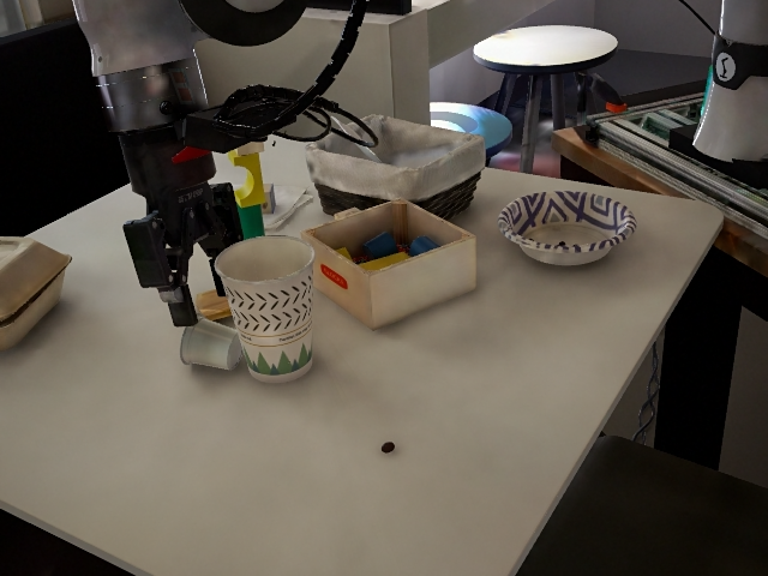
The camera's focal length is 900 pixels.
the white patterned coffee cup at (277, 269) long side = 13.2 cm
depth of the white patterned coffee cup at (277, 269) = 83.5 cm
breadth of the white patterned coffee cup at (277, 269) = 7.3 cm
